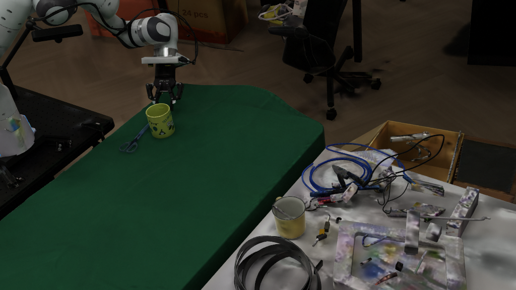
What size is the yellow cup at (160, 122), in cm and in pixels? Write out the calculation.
True size ≈ 12.5 cm
Endpoints: (155, 104), (165, 137)
Size in the image = √((165 - 155)² + (137 - 104)²) = 34 px
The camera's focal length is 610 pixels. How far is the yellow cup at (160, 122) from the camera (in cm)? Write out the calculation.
Distance = focal length · true size / size in the image = 610 · 12.5 / 34 = 224.3 cm
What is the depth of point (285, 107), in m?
2.22
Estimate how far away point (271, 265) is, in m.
1.68
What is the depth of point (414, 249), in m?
1.53
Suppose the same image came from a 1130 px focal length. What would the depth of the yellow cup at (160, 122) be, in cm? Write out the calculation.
Distance = focal length · true size / size in the image = 1130 · 12.5 / 34 = 415.4 cm
